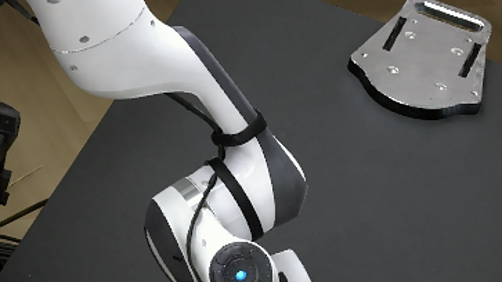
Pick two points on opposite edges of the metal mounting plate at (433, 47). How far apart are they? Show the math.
Physical size ≈ 17.0 cm
Edges: (366, 40), (482, 79)
Size in pixels = √((482 - 366)² + (79 - 40)²) = 122 px
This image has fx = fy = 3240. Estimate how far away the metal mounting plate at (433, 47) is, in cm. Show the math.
Depth = focal length × physical size / size in pixels = 3240 × 17.0 / 122 = 451.5 cm
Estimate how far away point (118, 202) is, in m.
4.081
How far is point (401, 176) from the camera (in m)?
4.280
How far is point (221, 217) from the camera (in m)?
3.491
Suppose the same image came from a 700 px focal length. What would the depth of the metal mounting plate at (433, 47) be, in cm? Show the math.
Depth = focal length × physical size / size in pixels = 700 × 17.0 / 122 = 97.5 cm
